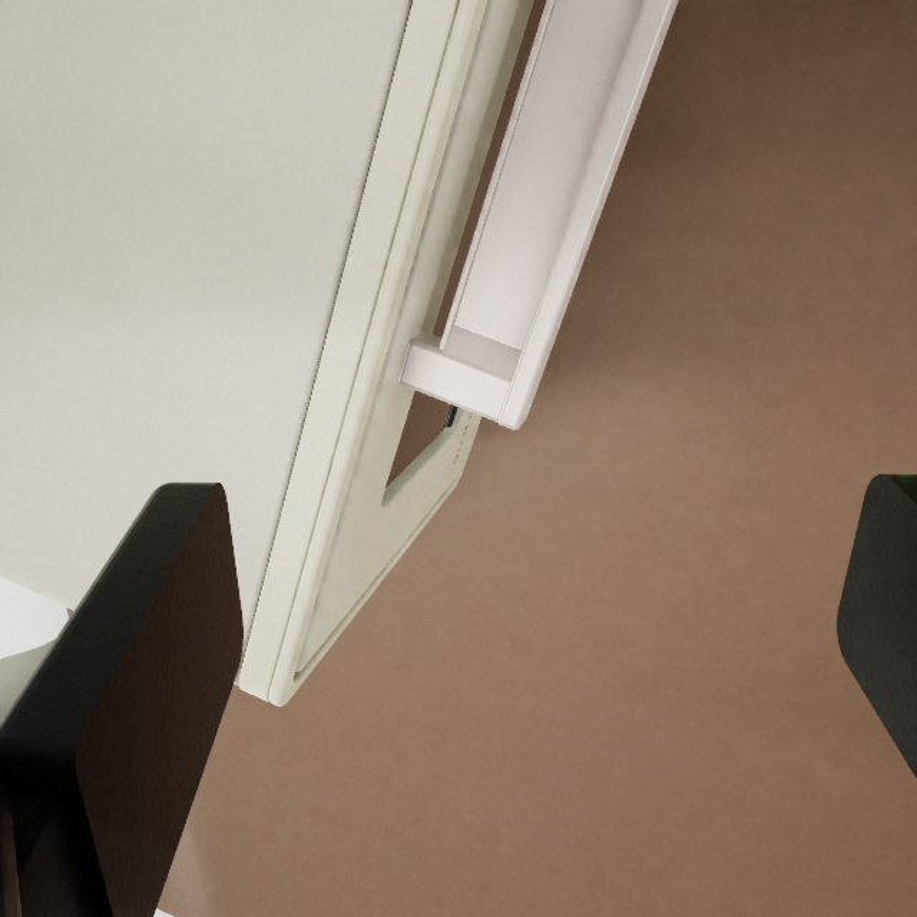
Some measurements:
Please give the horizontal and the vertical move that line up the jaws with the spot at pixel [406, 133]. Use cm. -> 1.9 cm left; 3.2 cm up
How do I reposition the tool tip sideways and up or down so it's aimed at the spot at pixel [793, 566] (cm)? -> 13.6 cm right; 15.9 cm down
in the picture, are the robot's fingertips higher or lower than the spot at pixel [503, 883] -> Higher
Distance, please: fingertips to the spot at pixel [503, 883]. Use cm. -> Roughly 43.6 cm
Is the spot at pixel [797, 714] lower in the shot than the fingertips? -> Yes
